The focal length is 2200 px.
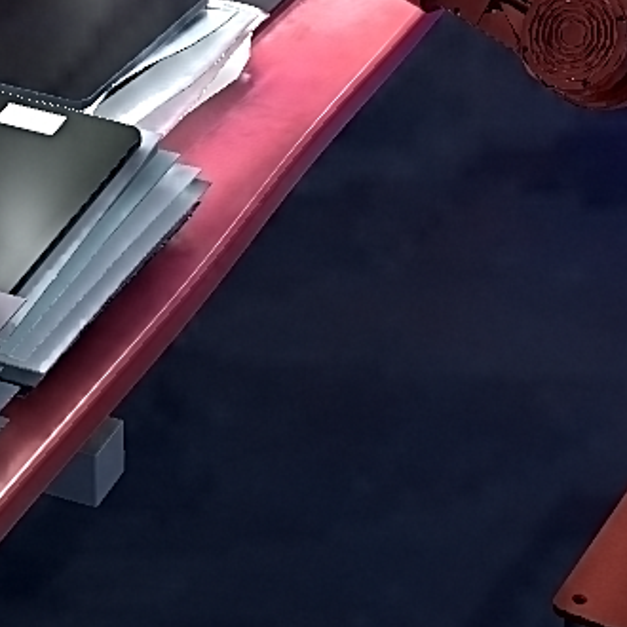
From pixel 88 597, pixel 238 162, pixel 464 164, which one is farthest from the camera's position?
pixel 464 164

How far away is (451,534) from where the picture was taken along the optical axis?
225.5 centimetres

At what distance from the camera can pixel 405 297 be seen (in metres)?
2.618

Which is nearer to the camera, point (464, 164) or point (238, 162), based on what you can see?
point (238, 162)

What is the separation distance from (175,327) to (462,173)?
5.404ft

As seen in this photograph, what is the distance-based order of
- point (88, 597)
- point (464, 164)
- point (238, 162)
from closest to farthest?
1. point (238, 162)
2. point (88, 597)
3. point (464, 164)

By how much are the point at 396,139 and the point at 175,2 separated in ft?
4.965

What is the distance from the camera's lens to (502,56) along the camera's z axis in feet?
10.311

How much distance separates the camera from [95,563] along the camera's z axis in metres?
2.196

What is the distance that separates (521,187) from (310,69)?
4.539 ft

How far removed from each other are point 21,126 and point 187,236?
0.122 m

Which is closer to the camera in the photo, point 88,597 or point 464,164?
point 88,597

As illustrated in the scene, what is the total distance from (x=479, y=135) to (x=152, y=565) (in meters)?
0.976

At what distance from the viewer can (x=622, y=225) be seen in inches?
109.22

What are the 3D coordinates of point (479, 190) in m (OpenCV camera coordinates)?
(0.214, -0.158, 2.830)

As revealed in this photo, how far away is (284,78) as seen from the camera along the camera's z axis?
147.3 centimetres

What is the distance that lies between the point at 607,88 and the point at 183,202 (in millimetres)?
258

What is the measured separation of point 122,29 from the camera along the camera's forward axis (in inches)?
55.00

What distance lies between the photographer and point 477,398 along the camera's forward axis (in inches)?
96.65

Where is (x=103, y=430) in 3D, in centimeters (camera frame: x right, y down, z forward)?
(-12.7, 7.1, 132.6)

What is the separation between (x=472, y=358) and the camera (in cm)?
251.9

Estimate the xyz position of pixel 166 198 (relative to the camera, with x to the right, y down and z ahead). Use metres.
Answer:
(-0.084, -0.065, 1.254)
